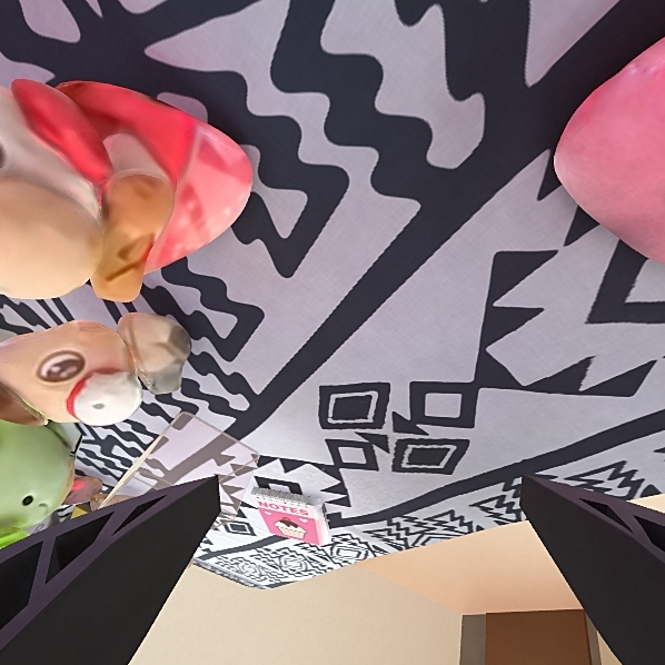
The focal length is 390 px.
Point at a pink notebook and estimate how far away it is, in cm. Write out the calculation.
Position in the image: (281, 514)
Edges: (258, 508), (327, 523)
Apparent size = sqrt((327 - 258)^2 + (523 - 508)^2) = 71 px
Real size ≈ 8.7 cm
Distance = focal length * real size / apparent size = 390 * 8.7 / 71 = 47.8 cm
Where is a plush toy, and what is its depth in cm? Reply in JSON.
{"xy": [25, 366], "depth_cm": 18.7}
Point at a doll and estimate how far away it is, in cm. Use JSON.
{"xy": [638, 150], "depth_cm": 11.2}
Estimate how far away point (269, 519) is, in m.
0.501
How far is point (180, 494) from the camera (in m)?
0.097
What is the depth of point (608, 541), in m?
0.079
